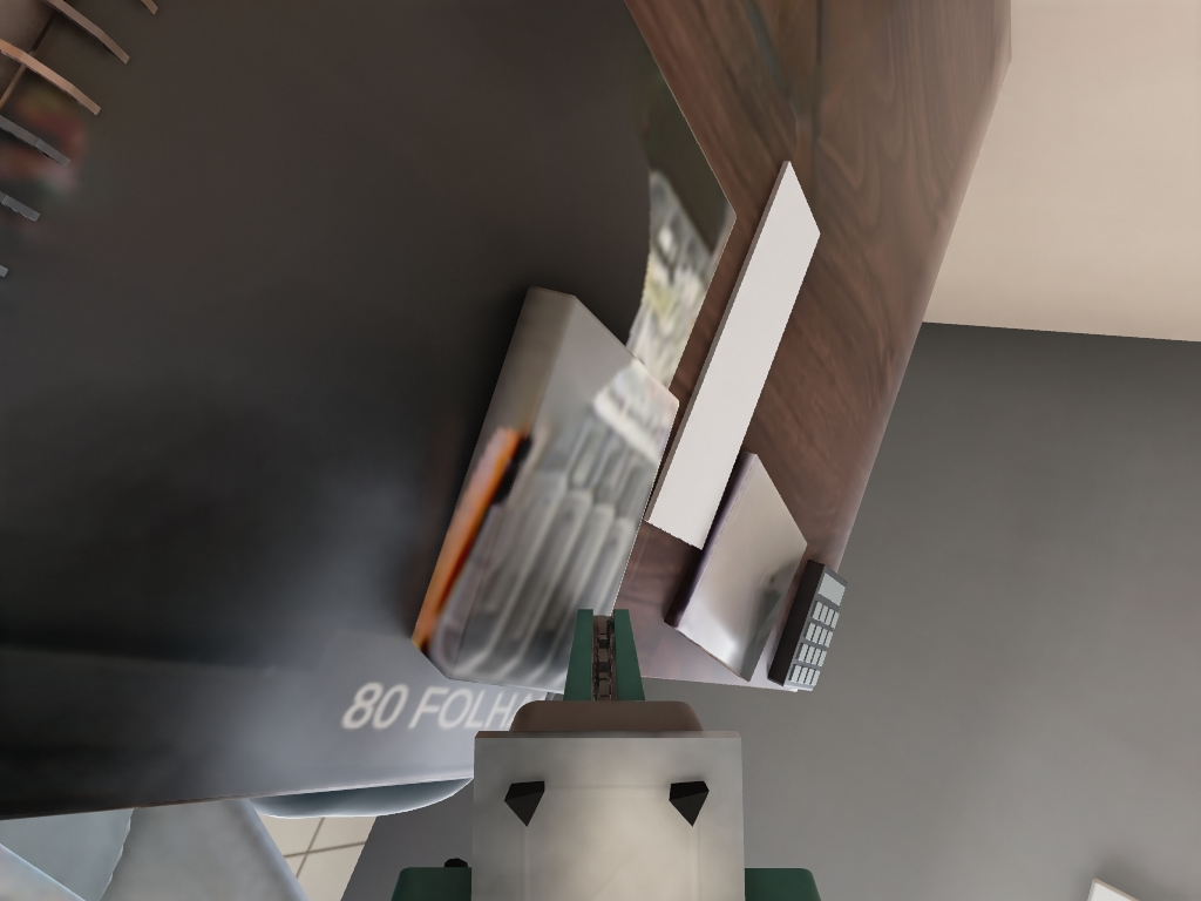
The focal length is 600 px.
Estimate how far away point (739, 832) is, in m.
0.060
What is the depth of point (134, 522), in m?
0.098
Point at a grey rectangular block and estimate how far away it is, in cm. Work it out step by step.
Position in the image: (516, 630)
Edge pixels: (491, 684), (609, 331)
Size in the image = √((609 − 491)² + (684 − 331)²) = 372 px
Actual size ≈ 9.1 cm
Depth = focal length × actual size / size in the image = 600 × 9.1 / 372 = 14.7 cm
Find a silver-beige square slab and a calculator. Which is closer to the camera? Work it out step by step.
Silver-beige square slab: at (733, 590), depth ≈ 30.6 cm
Calculator: at (794, 644), depth ≈ 39.2 cm
Comparison: 30.6 < 39.2
Closer to the camera: silver-beige square slab
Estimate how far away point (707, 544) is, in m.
0.281
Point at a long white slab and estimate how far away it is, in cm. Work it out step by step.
Position in the image: (719, 422)
Edge pixels: (672, 534), (803, 194)
Size in the image = √((803 − 672)² + (534 − 194)²) = 364 px
Actual size ≈ 17.1 cm
Depth = focal length × actual size / size in the image = 600 × 17.1 / 364 = 28.2 cm
